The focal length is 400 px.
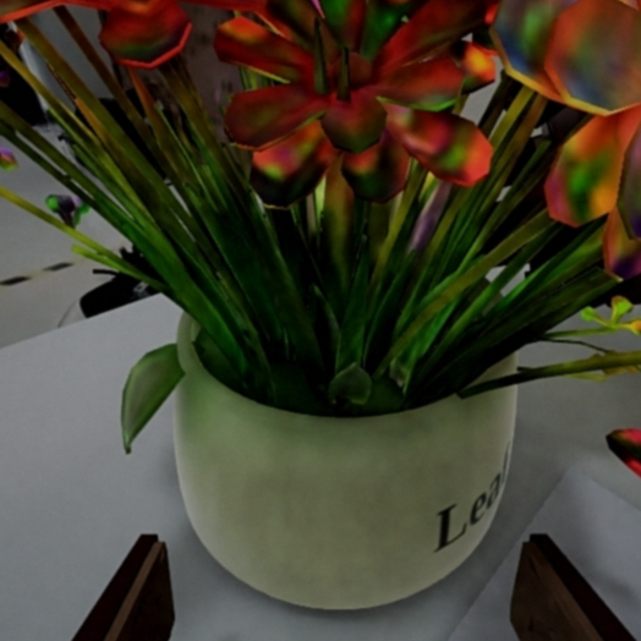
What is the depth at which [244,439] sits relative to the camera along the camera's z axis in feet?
0.297

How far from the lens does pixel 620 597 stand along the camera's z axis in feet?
0.392

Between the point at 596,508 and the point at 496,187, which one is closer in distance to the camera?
the point at 496,187

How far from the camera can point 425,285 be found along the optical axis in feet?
0.373

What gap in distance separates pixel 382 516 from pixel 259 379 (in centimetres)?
4.7

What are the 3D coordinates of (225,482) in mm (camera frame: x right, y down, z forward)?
(-24, 42, 99)

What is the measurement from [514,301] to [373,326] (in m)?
0.029

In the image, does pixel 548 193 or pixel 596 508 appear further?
pixel 596 508

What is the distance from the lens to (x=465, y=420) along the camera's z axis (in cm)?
9.2

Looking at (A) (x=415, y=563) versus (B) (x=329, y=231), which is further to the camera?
(A) (x=415, y=563)

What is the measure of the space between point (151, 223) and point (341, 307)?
43mm

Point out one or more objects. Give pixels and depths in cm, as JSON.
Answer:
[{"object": "cream flower pot", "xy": [357, 322], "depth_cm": 6.9}]

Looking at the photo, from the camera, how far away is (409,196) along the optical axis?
0.260 feet

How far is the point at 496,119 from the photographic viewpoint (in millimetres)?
85

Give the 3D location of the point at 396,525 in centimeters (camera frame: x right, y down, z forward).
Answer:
(1.9, 5.2, 9.6)

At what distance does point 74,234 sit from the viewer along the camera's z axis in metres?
0.077

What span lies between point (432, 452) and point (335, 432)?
24mm

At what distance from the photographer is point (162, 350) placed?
0.351 feet
